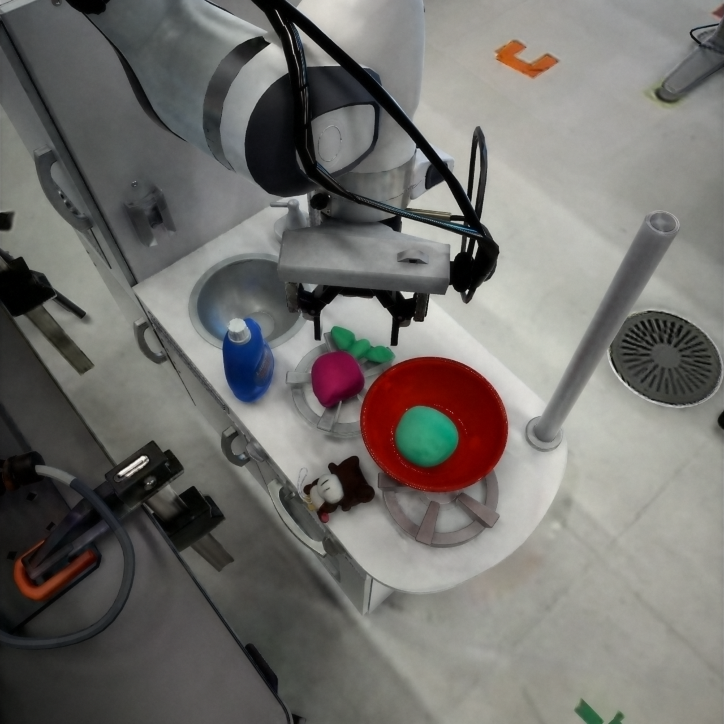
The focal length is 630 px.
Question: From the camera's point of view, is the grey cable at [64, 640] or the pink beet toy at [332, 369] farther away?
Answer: pink beet toy

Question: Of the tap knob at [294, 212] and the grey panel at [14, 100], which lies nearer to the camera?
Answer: grey panel

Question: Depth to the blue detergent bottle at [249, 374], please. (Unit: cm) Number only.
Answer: 71.9

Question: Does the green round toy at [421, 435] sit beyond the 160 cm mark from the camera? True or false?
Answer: false

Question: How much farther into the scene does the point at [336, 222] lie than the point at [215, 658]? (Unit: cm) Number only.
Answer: 17.4

